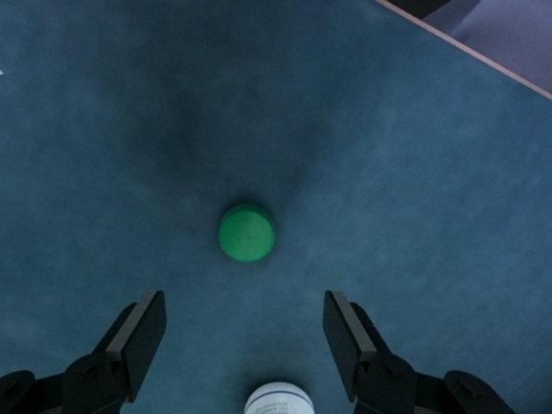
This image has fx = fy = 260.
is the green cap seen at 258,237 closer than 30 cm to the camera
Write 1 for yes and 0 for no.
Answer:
1
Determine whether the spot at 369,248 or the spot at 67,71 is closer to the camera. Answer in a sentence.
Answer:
The spot at 67,71 is closest.
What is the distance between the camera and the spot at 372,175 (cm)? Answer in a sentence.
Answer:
The depth is 20.4 cm.
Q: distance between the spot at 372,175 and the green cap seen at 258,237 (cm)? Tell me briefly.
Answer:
Around 9.6 cm.
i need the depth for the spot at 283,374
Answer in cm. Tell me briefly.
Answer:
Roughly 25.1 cm from the viewpoint.
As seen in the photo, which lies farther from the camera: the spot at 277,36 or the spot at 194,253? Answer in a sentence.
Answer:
The spot at 194,253 sits farther back.
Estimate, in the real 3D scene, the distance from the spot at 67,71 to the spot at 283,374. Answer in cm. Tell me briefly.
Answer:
30.0 cm
